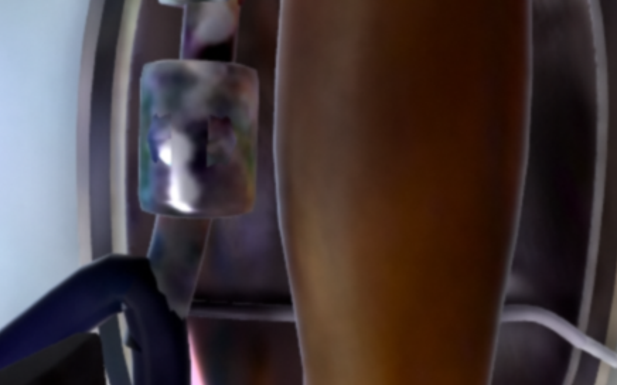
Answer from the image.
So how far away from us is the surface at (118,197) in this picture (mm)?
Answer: It's roughly 195 millimetres from the lens.
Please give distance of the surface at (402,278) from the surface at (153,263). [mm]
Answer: Around 59 millimetres.
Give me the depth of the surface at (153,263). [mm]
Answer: Roughly 151 millimetres from the viewpoint.
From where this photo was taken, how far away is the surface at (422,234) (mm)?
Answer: Roughly 107 millimetres.
